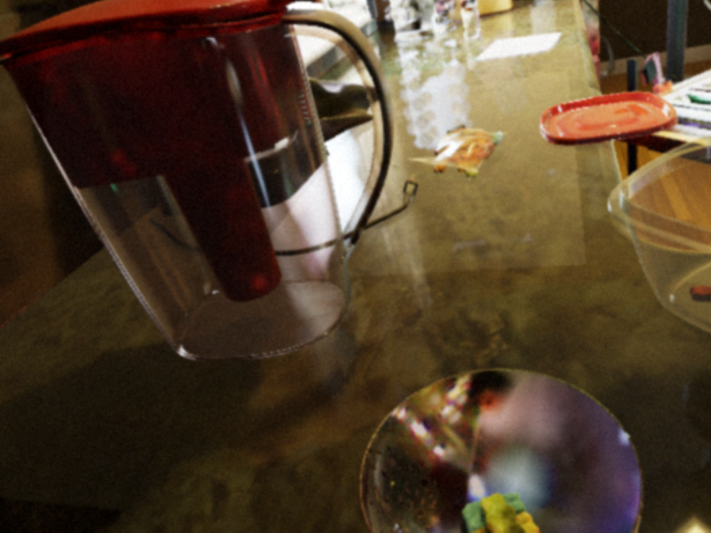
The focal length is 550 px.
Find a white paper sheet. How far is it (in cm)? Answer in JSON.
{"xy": [523, 42], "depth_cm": 122.6}
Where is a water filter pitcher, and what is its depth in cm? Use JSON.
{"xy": [216, 277], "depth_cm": 39.5}
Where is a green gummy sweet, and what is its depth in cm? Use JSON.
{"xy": [476, 514], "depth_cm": 27.6}
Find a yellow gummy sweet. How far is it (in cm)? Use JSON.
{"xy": [503, 514], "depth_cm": 26.4}
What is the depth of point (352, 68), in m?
1.44
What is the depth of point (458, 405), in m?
0.30
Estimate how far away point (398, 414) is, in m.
0.29
